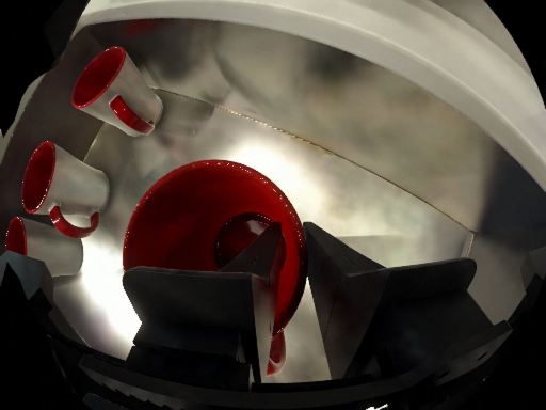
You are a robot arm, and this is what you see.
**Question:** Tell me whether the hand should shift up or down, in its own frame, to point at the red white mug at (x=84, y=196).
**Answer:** Down.

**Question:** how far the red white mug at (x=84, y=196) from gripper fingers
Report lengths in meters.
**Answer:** 0.271 m.

